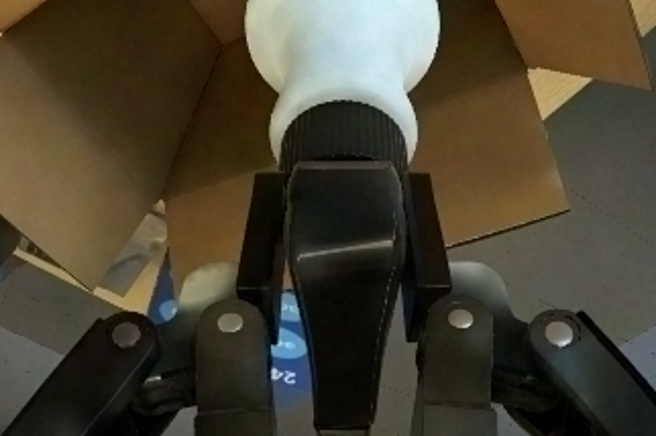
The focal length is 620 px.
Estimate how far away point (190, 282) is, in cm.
12.1
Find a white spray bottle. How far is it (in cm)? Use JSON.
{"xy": [369, 41], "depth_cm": 17.2}
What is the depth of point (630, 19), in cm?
30.1
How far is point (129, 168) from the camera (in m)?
0.50
